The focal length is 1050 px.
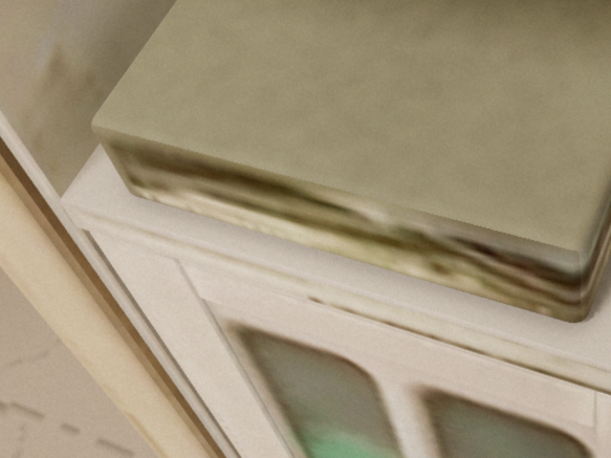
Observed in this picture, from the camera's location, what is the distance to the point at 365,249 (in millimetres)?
537

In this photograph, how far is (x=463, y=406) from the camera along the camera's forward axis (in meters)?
0.617

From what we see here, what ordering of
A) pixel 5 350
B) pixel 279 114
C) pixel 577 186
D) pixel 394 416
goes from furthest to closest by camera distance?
pixel 5 350 > pixel 394 416 > pixel 279 114 > pixel 577 186

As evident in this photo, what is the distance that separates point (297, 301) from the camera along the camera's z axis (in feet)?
1.946

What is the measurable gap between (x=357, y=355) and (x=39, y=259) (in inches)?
8.96

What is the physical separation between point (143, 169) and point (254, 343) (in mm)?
166

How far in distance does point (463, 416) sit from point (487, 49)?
22.6cm

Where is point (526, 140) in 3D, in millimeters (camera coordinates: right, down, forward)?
(104, -41, 493)

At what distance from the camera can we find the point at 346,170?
1.663ft

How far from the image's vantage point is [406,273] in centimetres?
53.8

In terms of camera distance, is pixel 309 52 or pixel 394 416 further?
pixel 394 416

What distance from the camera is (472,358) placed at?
0.551 meters

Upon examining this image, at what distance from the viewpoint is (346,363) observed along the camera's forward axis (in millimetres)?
646

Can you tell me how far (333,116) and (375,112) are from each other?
21 mm

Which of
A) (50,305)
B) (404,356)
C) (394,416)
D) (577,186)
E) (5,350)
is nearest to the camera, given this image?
(577,186)

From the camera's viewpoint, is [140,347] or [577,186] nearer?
[577,186]

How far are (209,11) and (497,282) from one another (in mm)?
229

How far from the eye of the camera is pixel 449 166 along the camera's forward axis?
1.623 feet

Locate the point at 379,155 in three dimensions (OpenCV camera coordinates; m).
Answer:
(0.036, -0.035, 0.508)

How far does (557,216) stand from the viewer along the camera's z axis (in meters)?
0.465

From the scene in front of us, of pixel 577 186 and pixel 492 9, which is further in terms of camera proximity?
pixel 492 9

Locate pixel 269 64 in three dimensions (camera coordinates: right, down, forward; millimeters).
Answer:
(-19, -88, 561)

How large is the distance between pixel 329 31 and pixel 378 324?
6.29 inches
